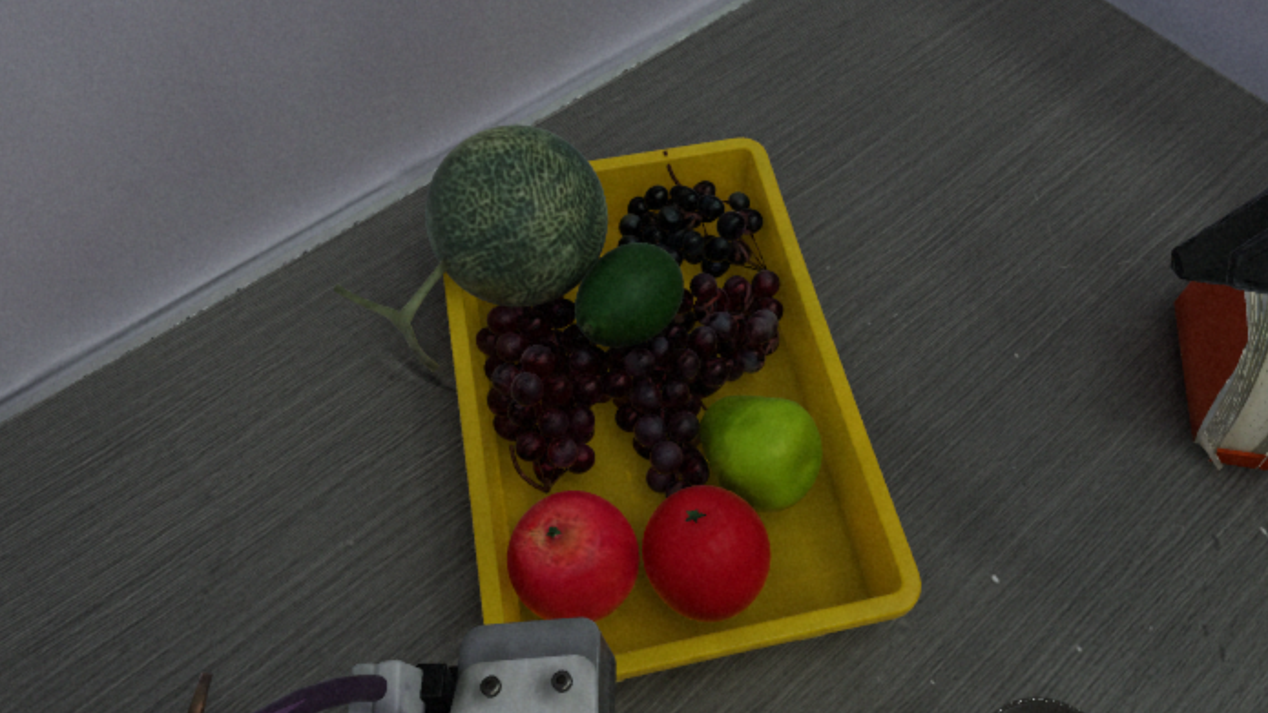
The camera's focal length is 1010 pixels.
the dark green avocado at column 644, row 301 width across (inches): 3.1
the dark green avocado at column 644, row 301 / the dark red grapes at column 509, row 394 distance (inches): 4.3
more distant: the dark red grapes at column 509, row 394 or the red apple at column 551, row 547: dark red grapes
the dark green avocado at column 644, row 301 z-depth (inches): 25.6
